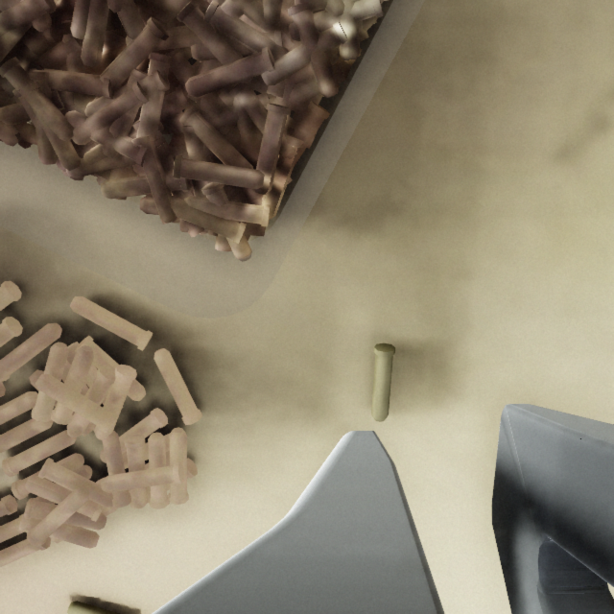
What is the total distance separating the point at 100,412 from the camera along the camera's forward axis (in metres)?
0.081

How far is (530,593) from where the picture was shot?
64 mm

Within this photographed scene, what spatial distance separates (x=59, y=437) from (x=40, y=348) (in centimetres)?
1.2

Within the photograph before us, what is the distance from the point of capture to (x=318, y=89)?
0.227 feet

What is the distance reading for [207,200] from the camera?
0.072 metres

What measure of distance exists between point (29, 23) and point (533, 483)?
0.202 ft

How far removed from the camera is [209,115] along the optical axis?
2.77 inches

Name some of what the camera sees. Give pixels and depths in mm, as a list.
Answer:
- short fastener (381, 400): 85 mm
- small cylindrical rod (36, 534): 87 mm

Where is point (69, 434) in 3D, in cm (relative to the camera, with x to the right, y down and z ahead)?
(-2.8, 1.5, 8.5)

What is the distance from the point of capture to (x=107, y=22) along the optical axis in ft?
0.220

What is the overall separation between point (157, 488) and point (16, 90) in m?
0.048

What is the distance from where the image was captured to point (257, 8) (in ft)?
0.215

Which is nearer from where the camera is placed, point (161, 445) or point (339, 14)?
point (339, 14)

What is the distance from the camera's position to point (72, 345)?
0.083 metres

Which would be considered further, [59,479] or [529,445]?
[59,479]

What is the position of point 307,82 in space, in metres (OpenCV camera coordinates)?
(0.000, -0.022, 0.069)
